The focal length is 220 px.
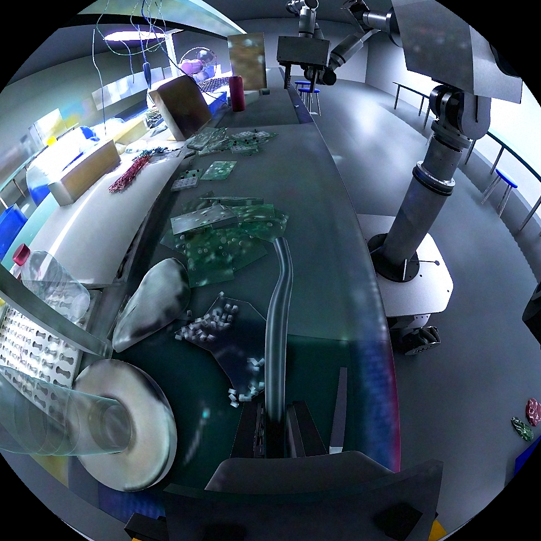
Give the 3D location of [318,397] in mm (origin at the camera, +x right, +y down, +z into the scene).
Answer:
(48, 125, 190)

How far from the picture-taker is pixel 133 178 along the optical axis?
16.38 inches

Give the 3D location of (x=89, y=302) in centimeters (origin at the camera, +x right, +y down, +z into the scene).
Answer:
(-26.5, 4.7, 24.6)

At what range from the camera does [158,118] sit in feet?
2.416

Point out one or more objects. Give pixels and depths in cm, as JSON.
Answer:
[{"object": "small tan cardboard box", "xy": [75, 183], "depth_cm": 38.4}, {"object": "dark flat tray", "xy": [232, 319], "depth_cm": 23.4}, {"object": "green circuit board", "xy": [249, 202], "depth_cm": 28.1}, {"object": "clear bottle", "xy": [90, 420], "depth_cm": 10.7}, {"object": "off-white thick disc", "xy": [140, 462], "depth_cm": 13.1}]

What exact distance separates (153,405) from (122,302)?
153 mm

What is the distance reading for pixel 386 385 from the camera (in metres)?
0.190

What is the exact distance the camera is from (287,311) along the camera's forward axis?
126mm

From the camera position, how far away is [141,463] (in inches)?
5.14

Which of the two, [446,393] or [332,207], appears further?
[446,393]

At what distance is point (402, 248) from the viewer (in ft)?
2.278

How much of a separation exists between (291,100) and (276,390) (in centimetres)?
119.9

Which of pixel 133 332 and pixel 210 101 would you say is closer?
pixel 133 332

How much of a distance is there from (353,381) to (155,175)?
0.516 meters

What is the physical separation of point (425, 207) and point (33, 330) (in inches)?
38.76

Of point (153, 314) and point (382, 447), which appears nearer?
point (382, 447)

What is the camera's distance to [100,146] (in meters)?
0.426

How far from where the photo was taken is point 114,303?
255mm
